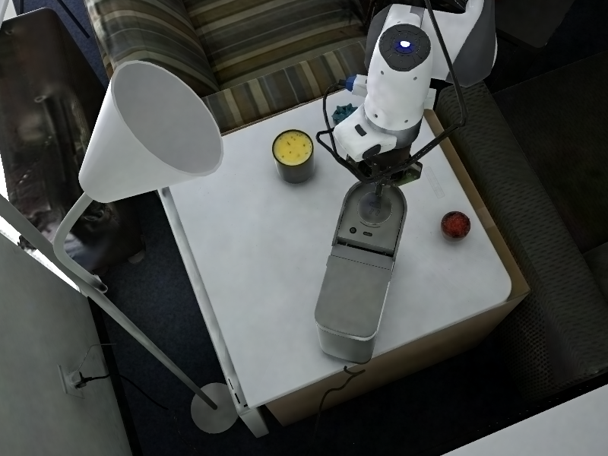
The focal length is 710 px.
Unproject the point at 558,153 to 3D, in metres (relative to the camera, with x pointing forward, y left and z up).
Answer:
(1.848, -0.659, 0.194)

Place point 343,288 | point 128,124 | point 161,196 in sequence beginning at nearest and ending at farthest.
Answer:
point 128,124, point 343,288, point 161,196

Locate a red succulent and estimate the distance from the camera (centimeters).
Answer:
(457, 226), 148.0 centimeters

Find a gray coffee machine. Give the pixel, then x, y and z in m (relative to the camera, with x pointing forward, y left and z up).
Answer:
(377, 220), at (1.239, -0.127, 0.013)

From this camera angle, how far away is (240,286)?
153.0cm

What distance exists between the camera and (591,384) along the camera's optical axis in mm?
2051

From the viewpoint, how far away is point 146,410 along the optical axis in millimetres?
2123

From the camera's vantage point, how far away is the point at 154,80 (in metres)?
0.640

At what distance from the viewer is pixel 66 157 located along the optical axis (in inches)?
73.63

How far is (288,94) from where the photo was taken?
173.9cm

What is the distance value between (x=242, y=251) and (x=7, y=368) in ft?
1.702

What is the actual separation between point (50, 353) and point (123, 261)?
618 mm

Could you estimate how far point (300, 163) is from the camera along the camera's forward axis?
4.947ft

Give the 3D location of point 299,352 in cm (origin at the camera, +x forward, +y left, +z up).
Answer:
(147.6, 0.9, -25.5)

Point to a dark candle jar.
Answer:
(299,158)

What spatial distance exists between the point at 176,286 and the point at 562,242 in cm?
118.8

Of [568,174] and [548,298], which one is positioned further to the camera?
[568,174]

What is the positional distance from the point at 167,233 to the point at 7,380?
1.011m

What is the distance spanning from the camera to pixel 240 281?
153.4 cm

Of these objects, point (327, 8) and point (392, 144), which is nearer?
point (392, 144)
